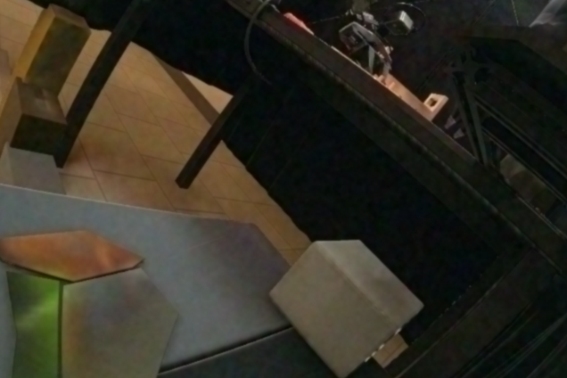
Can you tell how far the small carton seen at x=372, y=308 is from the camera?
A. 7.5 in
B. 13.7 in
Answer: B
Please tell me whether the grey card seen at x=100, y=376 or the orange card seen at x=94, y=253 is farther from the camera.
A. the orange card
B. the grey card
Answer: A
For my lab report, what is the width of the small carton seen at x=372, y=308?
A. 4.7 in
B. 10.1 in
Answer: A
